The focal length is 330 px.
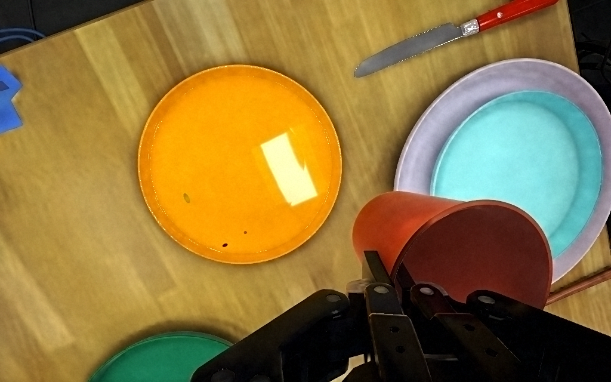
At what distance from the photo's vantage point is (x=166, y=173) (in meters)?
0.292

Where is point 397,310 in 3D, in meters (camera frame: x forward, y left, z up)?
(0.108, -0.030, -0.038)

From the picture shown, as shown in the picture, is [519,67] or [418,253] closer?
[418,253]

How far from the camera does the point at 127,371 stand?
0.325 meters

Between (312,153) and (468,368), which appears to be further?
(312,153)

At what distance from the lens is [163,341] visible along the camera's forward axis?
0.324m

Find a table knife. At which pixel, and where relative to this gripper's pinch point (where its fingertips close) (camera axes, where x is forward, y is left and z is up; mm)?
[442, 37], offset (139, -90, 181)

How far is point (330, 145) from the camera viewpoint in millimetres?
308

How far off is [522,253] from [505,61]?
0.718 ft

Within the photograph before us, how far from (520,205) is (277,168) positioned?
0.848 ft

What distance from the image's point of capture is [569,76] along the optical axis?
319mm

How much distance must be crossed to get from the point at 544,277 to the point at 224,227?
24.2 centimetres

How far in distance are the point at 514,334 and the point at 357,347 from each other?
0.173 ft

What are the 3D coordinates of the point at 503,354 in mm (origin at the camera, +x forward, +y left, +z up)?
(82, -49, -40)

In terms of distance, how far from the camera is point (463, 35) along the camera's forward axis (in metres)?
0.308

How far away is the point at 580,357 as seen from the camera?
93 mm

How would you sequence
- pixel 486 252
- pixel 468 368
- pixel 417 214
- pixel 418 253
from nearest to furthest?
pixel 468 368 < pixel 417 214 < pixel 486 252 < pixel 418 253

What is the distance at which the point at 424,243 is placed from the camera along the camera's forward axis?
22.9 cm
